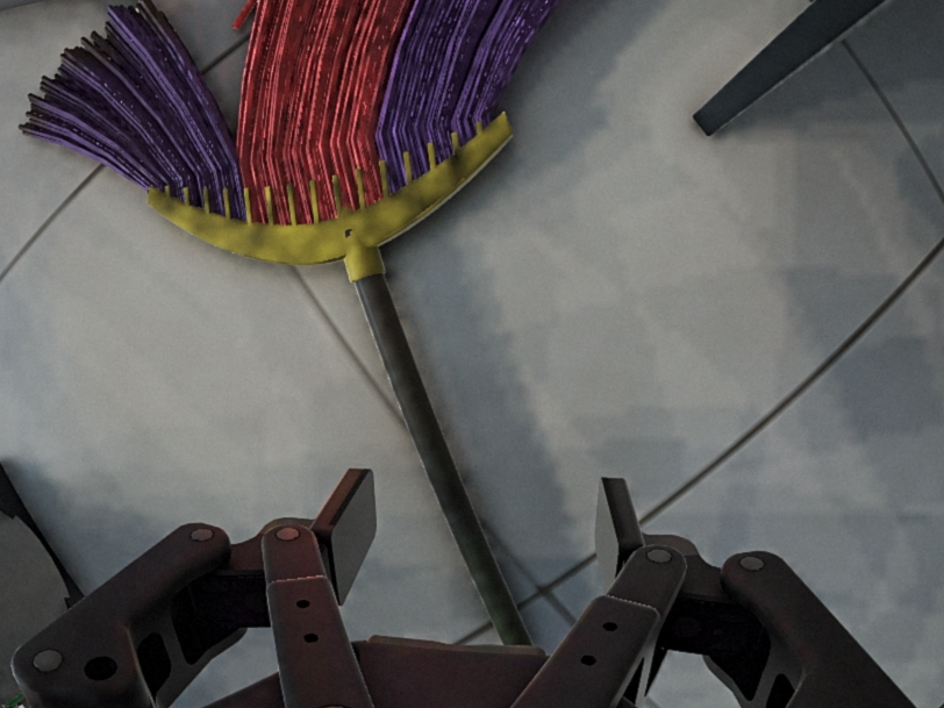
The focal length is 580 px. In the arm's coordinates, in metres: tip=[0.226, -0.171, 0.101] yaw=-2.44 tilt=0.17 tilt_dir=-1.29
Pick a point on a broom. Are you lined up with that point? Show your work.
Broom: at (378, 97)
Spot straight below the gripper: (486, 399)
Error right in the image ≈ -0.068 m
Error up in the image ≈ 0.171 m
Image right, in the arm's axes = (cos(yaw), sin(yaw)) = (cos(-2.44), sin(-2.44)) = (-0.764, -0.645)
Image up, in the arm's axes = (-sin(yaw), cos(yaw)) = (0.645, -0.764)
Move = error right × image right + error up × image up = -0.068 × (-0.764, -0.645) + 0.171 × (0.645, -0.764) = (0.162, -0.087) m
Goal = tip + move = (0.226, -0.171) + (0.162, -0.087) = (0.388, -0.258) m
Distance to move = √(0.162² + (-0.087)²) = 0.184 m
Lined up (within 0.02 m)? 0.184 ≥ 0.02, so no
